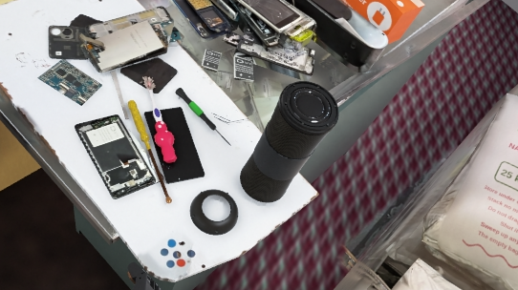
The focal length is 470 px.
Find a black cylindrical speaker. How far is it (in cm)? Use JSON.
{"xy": [271, 158], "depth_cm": 70.2}
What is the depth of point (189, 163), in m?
0.82
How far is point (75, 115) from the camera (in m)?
0.80
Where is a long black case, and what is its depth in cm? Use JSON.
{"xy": [331, 33], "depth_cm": 105.0}
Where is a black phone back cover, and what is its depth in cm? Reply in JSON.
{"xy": [59, 44], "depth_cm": 86.3}
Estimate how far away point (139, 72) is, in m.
0.89
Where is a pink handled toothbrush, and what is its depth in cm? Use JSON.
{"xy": [166, 136], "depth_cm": 80.6}
